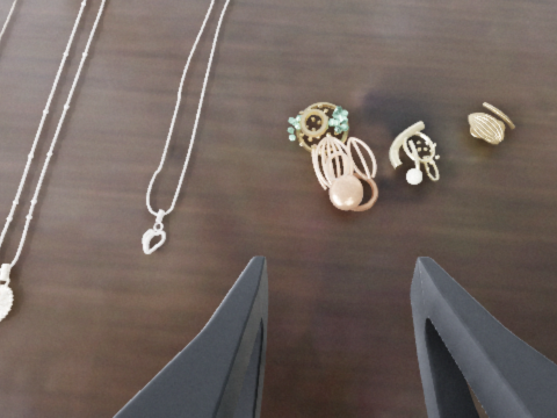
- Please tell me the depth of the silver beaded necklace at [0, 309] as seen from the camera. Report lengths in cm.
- 19.7 cm
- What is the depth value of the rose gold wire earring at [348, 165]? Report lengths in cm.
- 20.5 cm
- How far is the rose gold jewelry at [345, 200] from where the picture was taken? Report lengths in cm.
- 19.9 cm
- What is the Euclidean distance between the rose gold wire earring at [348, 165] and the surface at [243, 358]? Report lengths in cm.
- 14.1 cm
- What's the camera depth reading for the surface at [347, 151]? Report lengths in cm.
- 21.2 cm
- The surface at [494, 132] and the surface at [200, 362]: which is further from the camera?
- The surface at [494, 132]
